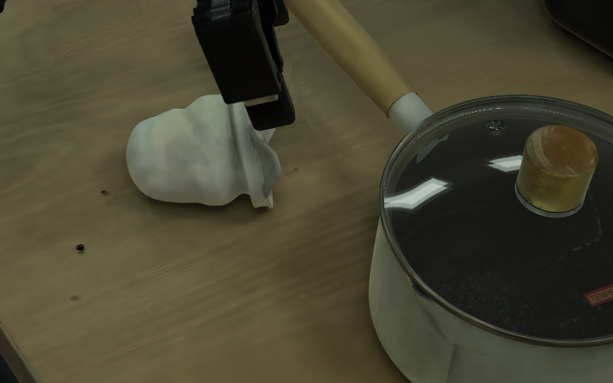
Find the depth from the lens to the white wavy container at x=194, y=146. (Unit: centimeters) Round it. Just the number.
93
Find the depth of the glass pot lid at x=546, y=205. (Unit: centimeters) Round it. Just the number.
85
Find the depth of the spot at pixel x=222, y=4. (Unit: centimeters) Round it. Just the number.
77
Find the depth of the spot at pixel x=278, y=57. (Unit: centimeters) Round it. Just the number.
82
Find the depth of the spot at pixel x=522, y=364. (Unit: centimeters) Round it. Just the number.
84
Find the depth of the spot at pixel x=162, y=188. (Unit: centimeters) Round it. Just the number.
95
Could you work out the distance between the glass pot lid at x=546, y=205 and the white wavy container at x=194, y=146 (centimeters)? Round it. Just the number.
20
